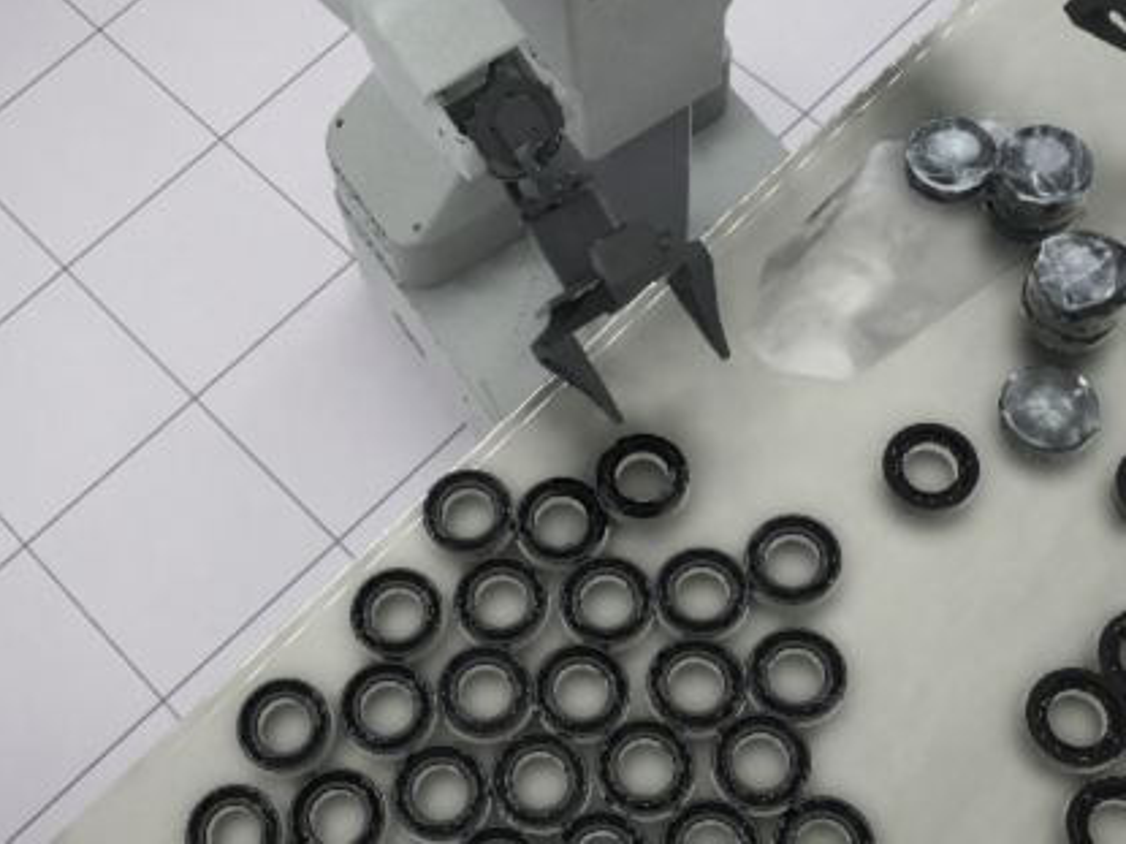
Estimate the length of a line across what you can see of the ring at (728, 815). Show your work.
True span ≈ 6.1 cm
Edge pixels: (668, 820), (754, 820)
Span in pixels = 754 - 668 = 86 px
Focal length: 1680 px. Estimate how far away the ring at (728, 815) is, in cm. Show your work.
Distance = focal length × true span / span in pixels = 1680 × 6.1 / 86 = 119.2 cm
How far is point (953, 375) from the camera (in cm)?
134.3
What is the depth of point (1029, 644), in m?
1.245
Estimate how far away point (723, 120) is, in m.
2.109
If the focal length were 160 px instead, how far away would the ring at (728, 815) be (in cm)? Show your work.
Distance = focal length × true span / span in pixels = 160 × 6.1 / 86 = 11.3 cm
